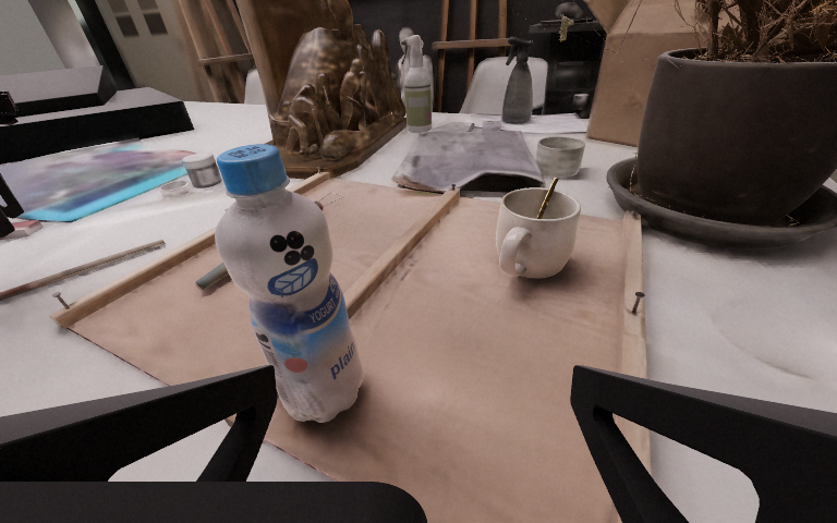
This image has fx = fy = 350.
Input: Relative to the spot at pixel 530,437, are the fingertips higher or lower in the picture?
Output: higher
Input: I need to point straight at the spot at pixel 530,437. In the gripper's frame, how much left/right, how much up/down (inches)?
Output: right 3.1in; down 4.6in
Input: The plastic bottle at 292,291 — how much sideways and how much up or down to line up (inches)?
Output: left 2.9in; up 0.2in
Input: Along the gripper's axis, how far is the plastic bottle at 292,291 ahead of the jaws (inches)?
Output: roughly 3.3in
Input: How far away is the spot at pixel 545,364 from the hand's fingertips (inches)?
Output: roughly 8.9in
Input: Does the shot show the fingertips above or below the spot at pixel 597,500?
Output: above
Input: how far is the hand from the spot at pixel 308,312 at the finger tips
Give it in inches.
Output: roughly 4.7in
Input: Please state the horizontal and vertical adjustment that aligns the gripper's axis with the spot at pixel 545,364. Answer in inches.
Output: right 4.3in; down 3.5in
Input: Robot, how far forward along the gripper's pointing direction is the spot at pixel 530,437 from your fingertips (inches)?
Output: roughly 4.6in
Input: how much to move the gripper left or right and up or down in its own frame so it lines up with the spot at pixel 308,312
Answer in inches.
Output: left 2.7in; down 0.4in
